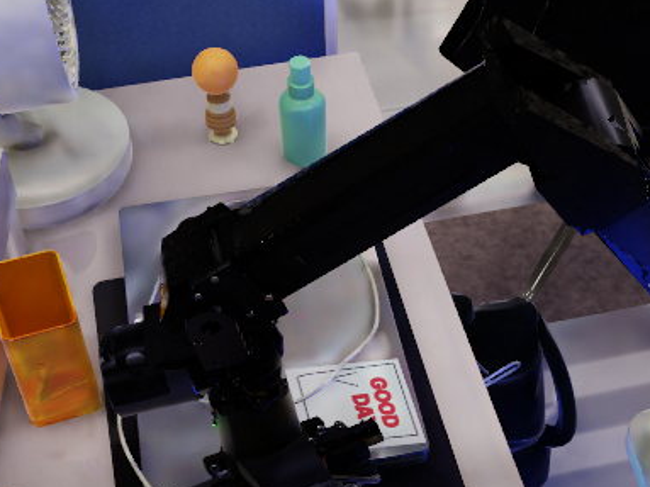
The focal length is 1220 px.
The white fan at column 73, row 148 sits 46 in from the camera.
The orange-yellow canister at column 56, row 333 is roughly 2 in across.
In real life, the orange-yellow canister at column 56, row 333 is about 5 in long.
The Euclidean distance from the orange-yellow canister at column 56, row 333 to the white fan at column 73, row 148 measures 12 in.
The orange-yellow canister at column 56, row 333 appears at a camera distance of 37 in.
